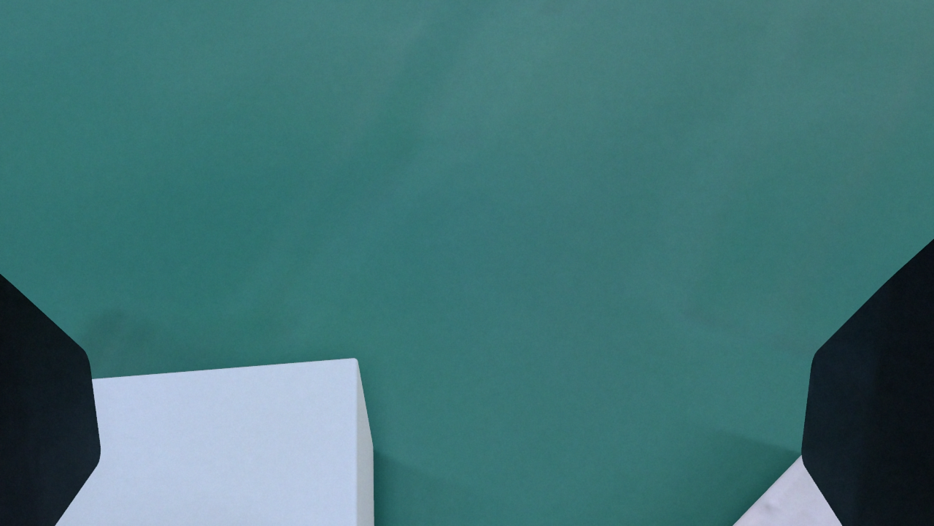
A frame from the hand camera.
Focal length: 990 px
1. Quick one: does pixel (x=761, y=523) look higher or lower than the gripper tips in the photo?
Pixel (x=761, y=523) is lower in the photo.
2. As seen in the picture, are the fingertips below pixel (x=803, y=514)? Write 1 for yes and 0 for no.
0.
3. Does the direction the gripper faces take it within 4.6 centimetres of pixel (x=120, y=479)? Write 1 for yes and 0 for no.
0
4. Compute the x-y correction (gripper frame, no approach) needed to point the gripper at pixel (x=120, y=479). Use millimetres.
To center pixel (x=120, y=479) on the tool axis, the gripper moves 58 millimetres to the left and 45 millimetres down.
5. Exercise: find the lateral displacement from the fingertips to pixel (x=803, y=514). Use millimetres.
Seen from the wrist camera, pixel (x=803, y=514) is offset from the fingertips by 56 millimetres to the right.
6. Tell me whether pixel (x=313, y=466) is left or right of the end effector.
To line up with pixel (x=313, y=466), the gripper must shift left.
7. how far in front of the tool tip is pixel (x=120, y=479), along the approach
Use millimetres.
Pixel (x=120, y=479) lies ahead of the gripper tips, along the gripper axis, by 62 millimetres.
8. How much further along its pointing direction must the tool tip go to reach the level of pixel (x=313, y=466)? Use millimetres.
The axial distance from the jaws to pixel (x=313, y=466) is 63 millimetres.
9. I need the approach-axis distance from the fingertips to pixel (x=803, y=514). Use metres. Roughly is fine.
Depth-wise, along the approach, pixel (x=803, y=514) lies in front of the fingers by 0.05 metres.
